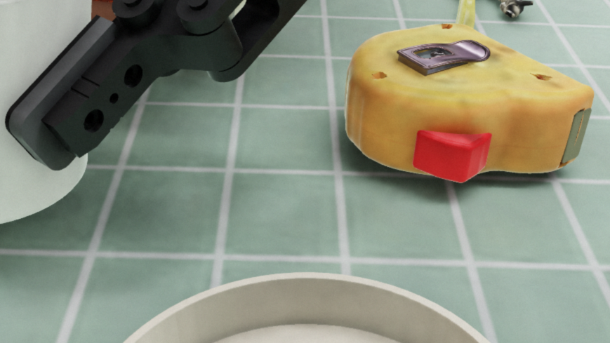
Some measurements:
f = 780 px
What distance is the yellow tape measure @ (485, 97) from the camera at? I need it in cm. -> about 25.4 cm
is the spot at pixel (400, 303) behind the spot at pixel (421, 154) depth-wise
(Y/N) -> N
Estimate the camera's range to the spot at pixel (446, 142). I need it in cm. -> about 25.2 cm
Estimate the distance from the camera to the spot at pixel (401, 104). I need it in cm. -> about 25.5 cm
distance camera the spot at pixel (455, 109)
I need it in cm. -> about 25.2 cm
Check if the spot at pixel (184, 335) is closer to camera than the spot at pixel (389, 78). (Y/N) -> Y
